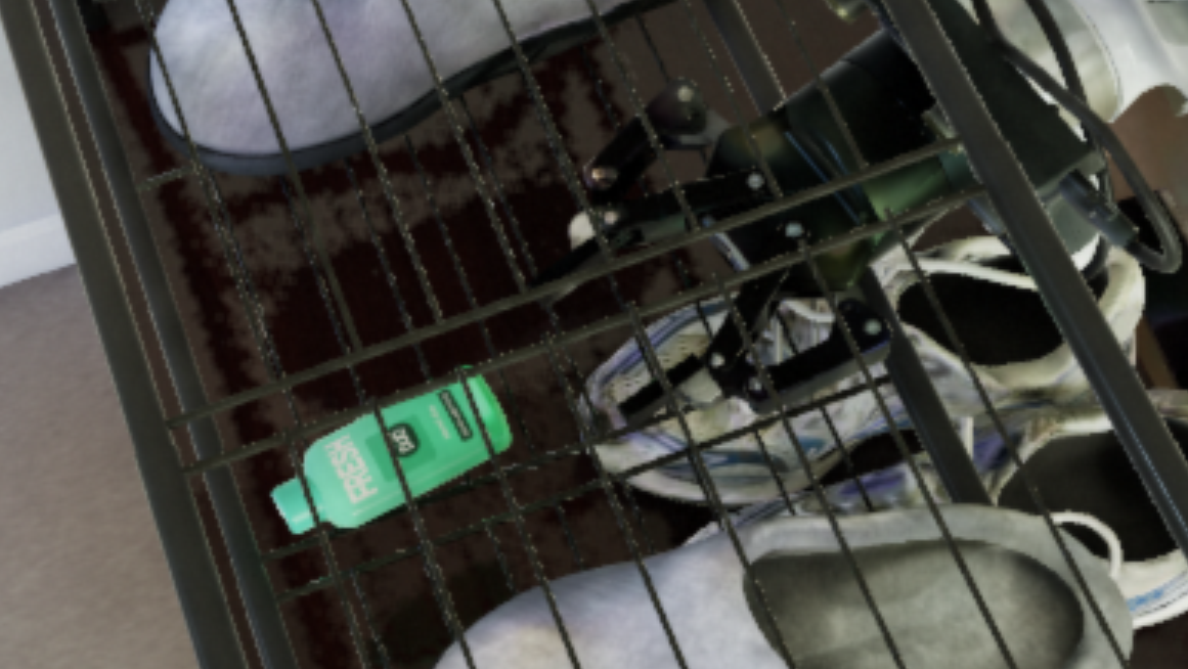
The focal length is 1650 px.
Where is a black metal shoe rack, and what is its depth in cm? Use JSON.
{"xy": [115, 323], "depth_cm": 53.7}
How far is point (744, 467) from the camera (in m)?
0.79
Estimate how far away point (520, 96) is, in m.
0.92
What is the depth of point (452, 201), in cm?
89.8
